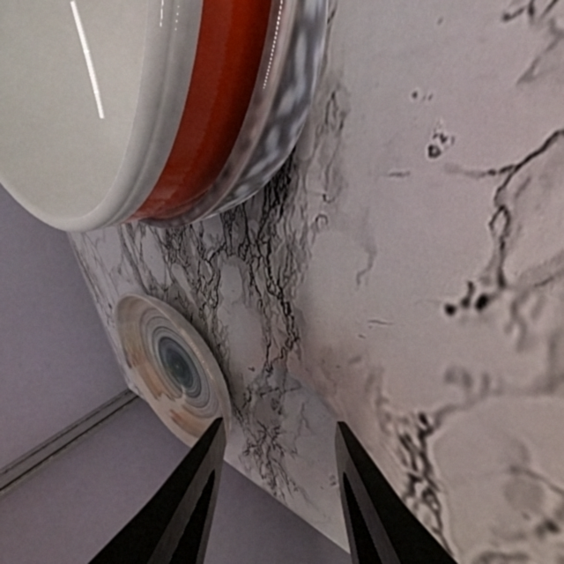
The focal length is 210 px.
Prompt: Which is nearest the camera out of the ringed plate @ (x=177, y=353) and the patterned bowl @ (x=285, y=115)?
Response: The patterned bowl is in front.

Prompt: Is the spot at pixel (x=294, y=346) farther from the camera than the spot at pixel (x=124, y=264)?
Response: no

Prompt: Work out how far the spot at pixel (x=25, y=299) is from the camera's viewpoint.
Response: About 32.4 centimeters from the camera.

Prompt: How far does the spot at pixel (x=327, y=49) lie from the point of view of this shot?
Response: Approximately 8.4 centimeters.

